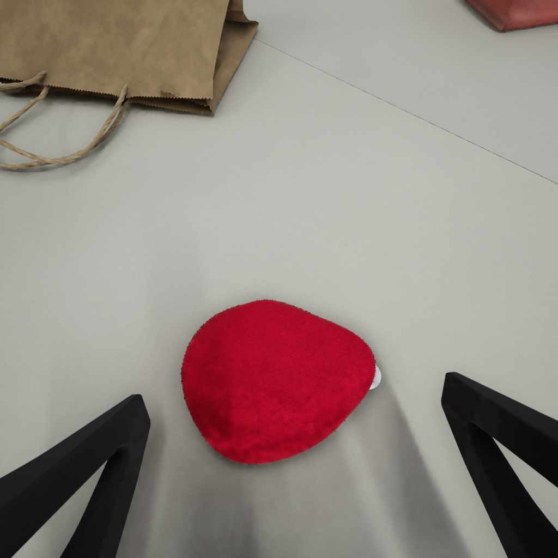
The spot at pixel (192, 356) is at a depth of 5 inches.
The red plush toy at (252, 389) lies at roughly 4 inches from the camera.
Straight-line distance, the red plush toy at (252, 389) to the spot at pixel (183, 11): 11 inches.
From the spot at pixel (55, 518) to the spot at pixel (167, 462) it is 2 inches.
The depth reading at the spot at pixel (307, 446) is 4 inches.
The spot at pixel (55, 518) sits 5 inches from the camera.
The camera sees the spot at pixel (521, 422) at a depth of 3 inches.
